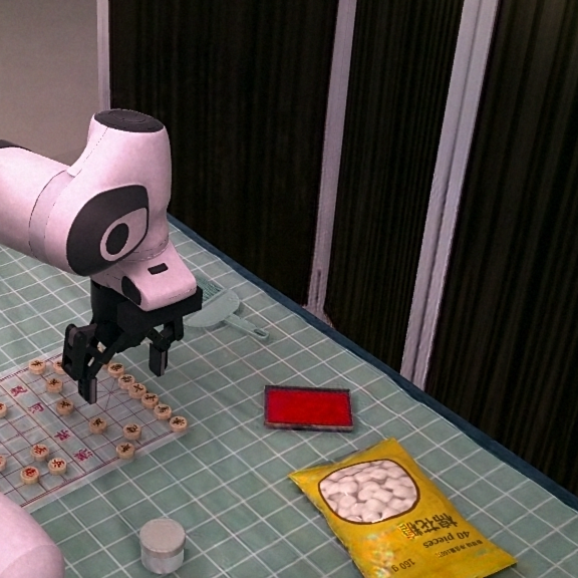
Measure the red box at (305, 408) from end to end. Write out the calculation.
Real size ≈ 12.7 cm
Edge pixels: (264, 406), (353, 411)
Size in the image = √((353 - 264)² + (411 - 406)²) = 89 px
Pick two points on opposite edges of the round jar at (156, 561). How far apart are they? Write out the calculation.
Real size ≈ 4.9 cm
Edge pixels: (141, 561), (182, 562)
Size in the image = √((182 - 141)² + (562 - 561)²) = 41 px
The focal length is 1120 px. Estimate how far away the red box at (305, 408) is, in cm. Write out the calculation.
Depth = focal length · real size / size in the image = 1120 · 12.7 / 89 = 159.8 cm
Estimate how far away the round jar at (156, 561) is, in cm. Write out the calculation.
Depth = focal length · real size / size in the image = 1120 · 4.9 / 41 = 133.9 cm
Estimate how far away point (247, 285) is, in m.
1.878
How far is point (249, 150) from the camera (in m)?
2.383
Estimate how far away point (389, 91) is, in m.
2.141
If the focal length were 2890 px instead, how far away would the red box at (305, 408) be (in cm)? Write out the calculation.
Depth = focal length · real size / size in the image = 2890 · 12.7 / 89 = 412.4 cm
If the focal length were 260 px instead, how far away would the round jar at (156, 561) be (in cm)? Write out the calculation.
Depth = focal length · real size / size in the image = 260 · 4.9 / 41 = 31.1 cm
